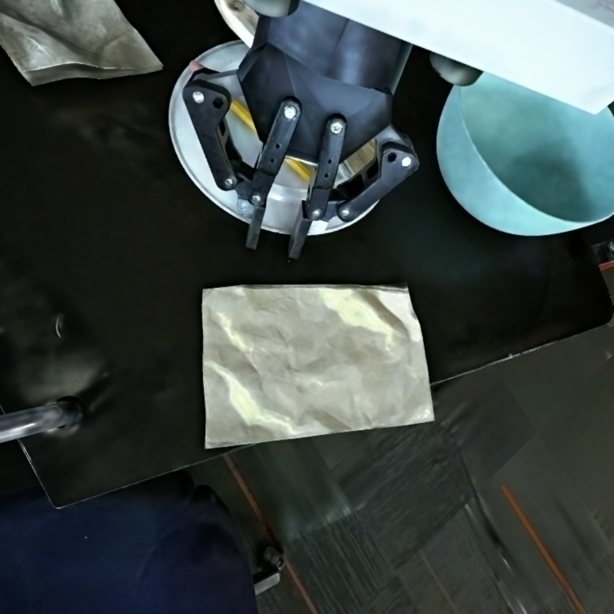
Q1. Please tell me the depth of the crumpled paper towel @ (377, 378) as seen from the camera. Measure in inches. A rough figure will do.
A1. Roughly 10 inches from the viewpoint.

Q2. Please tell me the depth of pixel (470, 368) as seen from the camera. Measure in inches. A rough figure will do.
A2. Roughly 12 inches from the viewpoint.

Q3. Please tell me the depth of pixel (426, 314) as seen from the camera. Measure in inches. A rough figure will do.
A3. Roughly 12 inches from the viewpoint.

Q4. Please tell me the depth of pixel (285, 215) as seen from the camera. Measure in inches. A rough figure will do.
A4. Roughly 11 inches from the viewpoint.

